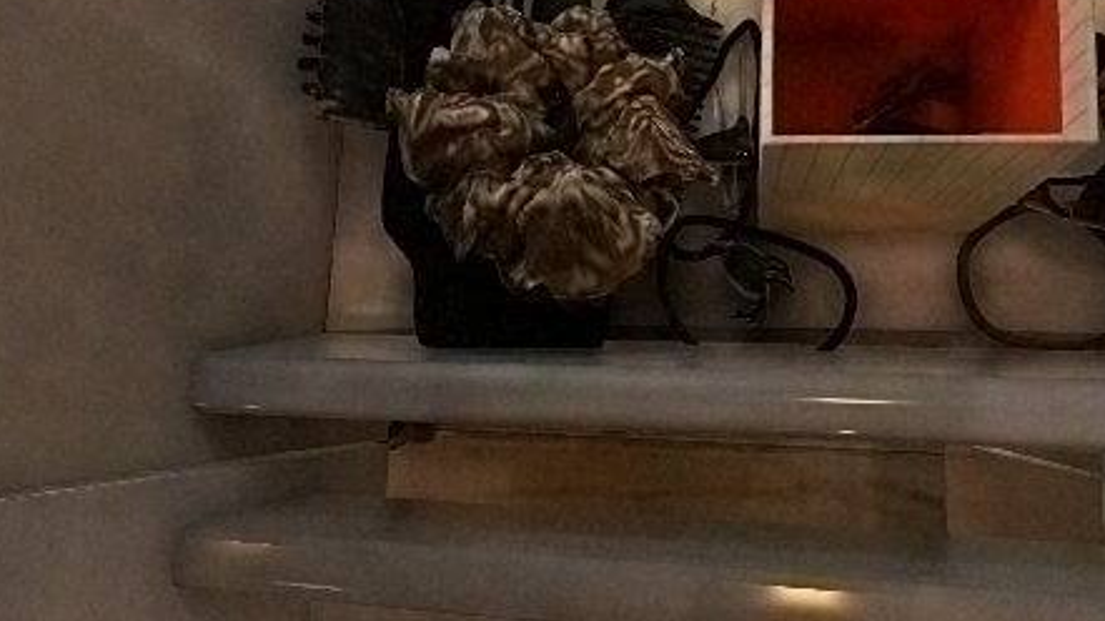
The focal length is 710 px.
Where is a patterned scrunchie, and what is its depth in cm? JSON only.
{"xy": [577, 201], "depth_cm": 19.2}
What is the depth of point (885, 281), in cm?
24.3
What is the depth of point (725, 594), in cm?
17.3
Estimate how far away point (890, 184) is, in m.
0.190
